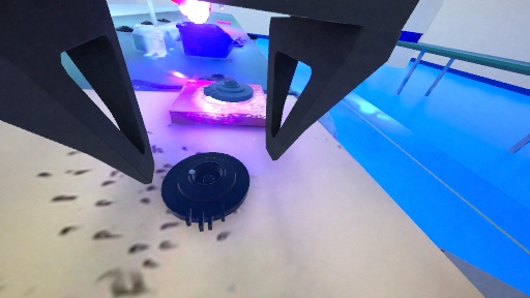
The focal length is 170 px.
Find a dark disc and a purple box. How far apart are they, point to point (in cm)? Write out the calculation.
Dark disc: pixel (219, 90), depth ≈ 19.1 cm
Purple box: pixel (211, 45), depth ≈ 38.3 cm
Offset across the image ≈ 18.2 cm
Depth offset = 38.3 - 19.1 = 19.2 cm
Straight-line distance = √(offset across the image² + depth offset²) = √(18.2² + 19.2²) = 26.5 cm
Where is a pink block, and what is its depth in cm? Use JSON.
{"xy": [217, 111], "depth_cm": 16.9}
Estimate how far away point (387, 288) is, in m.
0.081
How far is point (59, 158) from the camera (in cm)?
11.7
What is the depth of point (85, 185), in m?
0.104
